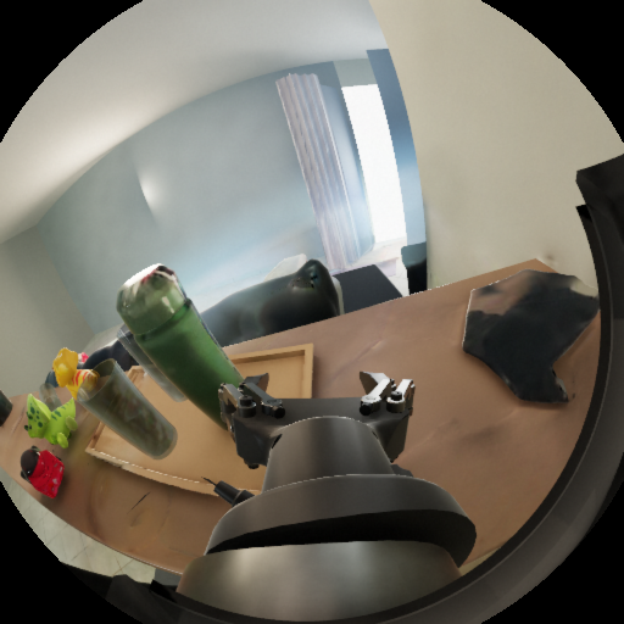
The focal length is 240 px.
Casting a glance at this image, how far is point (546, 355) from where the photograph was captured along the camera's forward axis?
0.197 metres

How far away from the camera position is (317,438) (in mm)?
73

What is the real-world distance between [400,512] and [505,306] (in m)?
0.383

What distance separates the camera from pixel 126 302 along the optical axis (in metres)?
0.154

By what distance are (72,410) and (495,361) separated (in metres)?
0.787

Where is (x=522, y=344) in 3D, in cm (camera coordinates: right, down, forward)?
(27.0, 4.1, 23.0)

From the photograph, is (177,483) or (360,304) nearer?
(177,483)

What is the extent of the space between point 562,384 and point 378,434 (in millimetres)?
299

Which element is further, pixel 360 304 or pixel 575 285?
pixel 360 304

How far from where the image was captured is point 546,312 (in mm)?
242

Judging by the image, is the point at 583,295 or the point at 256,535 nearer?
the point at 256,535

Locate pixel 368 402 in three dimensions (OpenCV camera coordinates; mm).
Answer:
(29, 46, 115)

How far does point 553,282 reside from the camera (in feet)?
0.837

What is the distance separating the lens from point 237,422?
0.352 feet

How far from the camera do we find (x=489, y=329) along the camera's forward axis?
0.903 ft

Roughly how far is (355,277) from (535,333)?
55.62 inches

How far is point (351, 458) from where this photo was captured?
0.198 feet
